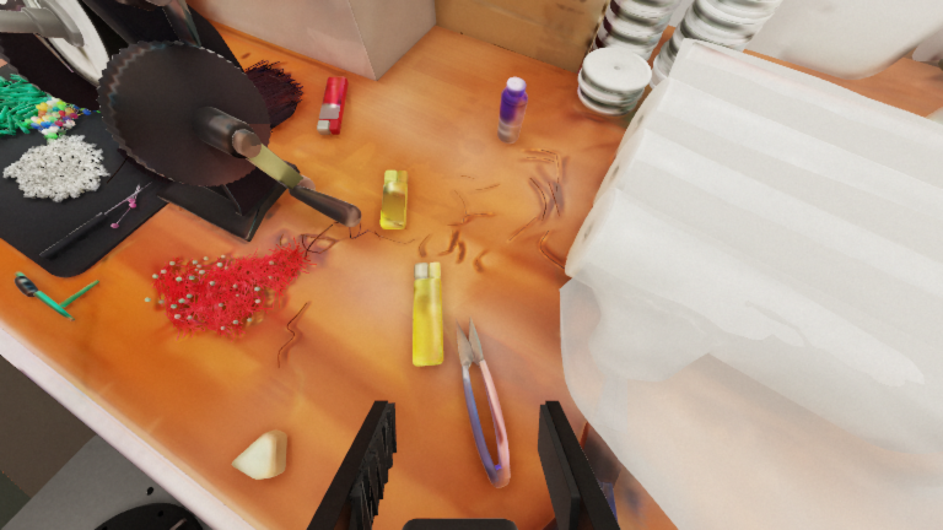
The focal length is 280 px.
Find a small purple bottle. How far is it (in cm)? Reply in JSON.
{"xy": [517, 108], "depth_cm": 24.7}
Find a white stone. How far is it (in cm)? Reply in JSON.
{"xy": [264, 461], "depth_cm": 16.9}
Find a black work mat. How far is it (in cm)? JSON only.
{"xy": [17, 214], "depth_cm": 23.9}
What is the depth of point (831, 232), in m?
0.173
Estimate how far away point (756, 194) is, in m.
0.182
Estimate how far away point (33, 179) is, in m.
0.246
